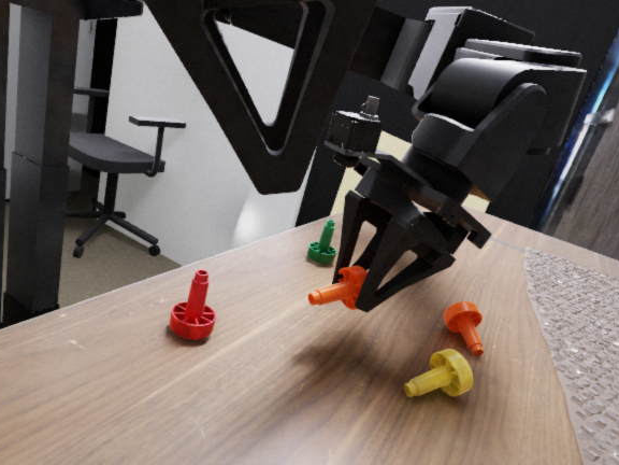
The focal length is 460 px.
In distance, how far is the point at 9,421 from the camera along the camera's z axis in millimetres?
231

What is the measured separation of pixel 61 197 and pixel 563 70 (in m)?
0.66

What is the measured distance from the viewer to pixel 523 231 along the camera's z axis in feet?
3.24

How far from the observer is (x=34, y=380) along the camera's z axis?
261 millimetres

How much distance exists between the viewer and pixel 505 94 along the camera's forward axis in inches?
12.75

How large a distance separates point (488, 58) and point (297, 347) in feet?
0.97

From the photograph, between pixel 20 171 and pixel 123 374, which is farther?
pixel 20 171

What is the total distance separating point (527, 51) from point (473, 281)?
33.1 cm

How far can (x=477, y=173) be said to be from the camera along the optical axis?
1.083ft

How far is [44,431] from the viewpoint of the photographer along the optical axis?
23.2 cm

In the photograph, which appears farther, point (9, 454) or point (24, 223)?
point (24, 223)

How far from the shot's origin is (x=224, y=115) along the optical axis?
5.56 inches

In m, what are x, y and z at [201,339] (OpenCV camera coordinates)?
(-0.081, 0.080, 0.342)

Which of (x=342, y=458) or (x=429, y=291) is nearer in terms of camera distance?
(x=342, y=458)

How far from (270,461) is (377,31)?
55.2 centimetres

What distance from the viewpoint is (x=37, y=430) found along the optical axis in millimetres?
231

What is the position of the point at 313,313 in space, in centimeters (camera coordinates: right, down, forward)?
(0.3, 7.4, 42.6)

